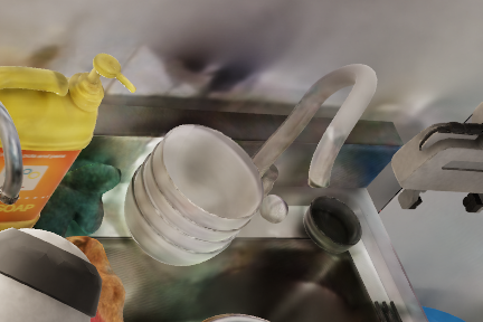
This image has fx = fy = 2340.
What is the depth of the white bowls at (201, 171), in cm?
267.7
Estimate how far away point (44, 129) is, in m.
2.433
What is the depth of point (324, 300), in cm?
287.5
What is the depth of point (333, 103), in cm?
279.3
